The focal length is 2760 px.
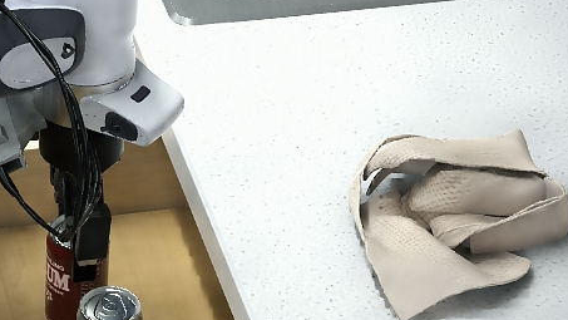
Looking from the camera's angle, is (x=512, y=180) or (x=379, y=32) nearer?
(x=512, y=180)

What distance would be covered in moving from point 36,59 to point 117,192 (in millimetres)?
412

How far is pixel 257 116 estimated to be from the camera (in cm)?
256.5

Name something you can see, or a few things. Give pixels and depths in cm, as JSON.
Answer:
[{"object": "silver soda can", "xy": [105, 319], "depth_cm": 240.0}, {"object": "beige cloth", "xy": [439, 197], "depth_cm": 240.9}]

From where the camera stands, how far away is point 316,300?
92.87 inches

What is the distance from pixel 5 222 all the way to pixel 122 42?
1.242 feet

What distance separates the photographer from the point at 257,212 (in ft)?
8.037

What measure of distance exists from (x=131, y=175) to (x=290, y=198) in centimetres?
24.3

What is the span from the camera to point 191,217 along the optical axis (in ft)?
8.817

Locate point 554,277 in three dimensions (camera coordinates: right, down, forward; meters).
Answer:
(0.235, 0.102, 2.406)

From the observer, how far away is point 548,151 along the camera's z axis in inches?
100.51

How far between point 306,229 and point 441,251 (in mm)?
134

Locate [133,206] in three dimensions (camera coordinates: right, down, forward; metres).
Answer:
(-0.146, 0.045, 2.682)

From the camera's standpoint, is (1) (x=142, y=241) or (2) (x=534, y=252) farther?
(1) (x=142, y=241)

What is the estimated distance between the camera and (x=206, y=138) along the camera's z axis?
2532 millimetres

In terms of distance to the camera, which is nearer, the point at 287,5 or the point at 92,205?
the point at 92,205

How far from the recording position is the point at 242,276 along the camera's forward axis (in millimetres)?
2377

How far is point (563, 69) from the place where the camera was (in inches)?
104.71
